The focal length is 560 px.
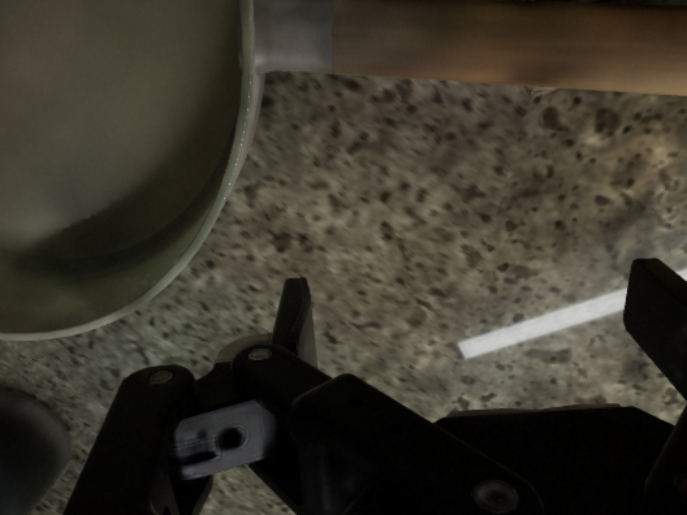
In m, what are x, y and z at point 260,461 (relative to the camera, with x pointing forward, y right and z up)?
(0.116, -0.017, -0.042)

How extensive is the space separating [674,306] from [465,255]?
0.469 feet

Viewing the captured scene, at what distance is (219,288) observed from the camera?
30.6cm

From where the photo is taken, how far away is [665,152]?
234mm

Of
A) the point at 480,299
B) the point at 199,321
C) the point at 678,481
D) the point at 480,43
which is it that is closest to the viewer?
the point at 678,481

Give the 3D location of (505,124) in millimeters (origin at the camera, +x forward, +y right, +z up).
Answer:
(243, 70, 58)

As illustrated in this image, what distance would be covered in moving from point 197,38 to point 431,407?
22.1 centimetres

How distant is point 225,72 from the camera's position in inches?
10.00

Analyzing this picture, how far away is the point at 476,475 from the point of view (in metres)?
0.073

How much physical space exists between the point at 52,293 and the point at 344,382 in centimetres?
25.5

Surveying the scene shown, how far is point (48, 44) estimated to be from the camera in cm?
26.6

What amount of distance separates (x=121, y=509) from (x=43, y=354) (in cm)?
31.6

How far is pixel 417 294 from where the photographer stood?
284mm

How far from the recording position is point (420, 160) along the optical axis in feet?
0.842

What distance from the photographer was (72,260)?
1.020 feet

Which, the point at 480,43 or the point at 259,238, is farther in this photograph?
the point at 259,238

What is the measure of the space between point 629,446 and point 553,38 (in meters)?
0.141

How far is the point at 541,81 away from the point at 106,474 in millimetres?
173

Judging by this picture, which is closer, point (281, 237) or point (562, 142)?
point (562, 142)

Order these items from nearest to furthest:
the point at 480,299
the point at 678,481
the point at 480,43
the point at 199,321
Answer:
1. the point at 678,481
2. the point at 480,43
3. the point at 480,299
4. the point at 199,321

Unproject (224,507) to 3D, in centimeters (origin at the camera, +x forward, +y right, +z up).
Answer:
(37.3, -7.9, -16.6)

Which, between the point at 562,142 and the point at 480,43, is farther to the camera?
the point at 562,142

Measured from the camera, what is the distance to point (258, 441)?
11.3 cm
